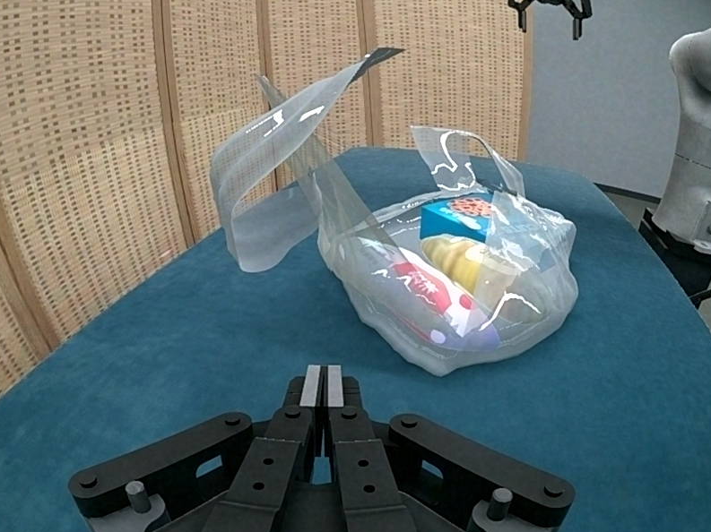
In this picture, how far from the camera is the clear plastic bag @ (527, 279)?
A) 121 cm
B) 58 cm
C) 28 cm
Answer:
C)
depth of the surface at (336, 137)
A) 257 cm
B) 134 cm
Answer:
B)
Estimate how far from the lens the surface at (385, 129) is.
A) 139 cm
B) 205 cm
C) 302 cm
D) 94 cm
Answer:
A)
